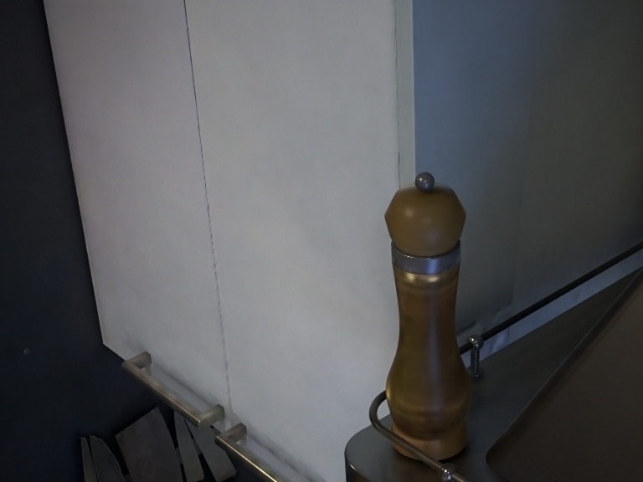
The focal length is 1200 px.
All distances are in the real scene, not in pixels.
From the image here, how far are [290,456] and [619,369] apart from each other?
56.6 centimetres

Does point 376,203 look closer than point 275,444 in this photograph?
Yes

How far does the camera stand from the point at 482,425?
95.8 cm

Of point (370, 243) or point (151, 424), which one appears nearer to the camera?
point (370, 243)

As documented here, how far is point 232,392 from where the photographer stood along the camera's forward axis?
1.388 metres

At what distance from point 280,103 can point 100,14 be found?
0.313 metres

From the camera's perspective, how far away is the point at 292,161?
1.121m

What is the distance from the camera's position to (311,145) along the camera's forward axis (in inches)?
42.82

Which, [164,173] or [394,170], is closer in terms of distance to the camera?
[394,170]

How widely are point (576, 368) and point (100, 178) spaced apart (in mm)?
761

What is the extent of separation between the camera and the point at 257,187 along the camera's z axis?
46.68 inches

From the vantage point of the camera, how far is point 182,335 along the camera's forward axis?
143.8 cm

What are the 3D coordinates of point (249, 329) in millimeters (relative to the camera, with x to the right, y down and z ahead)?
(-78, 96, 1301)

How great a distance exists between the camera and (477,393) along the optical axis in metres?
0.995

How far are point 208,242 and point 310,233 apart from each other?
0.649 ft

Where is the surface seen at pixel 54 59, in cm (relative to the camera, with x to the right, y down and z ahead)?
(-32.0, -21.7, 143.7)

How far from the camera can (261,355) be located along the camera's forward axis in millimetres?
1302

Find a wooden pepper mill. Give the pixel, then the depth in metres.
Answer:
(418,238), 0.828 metres
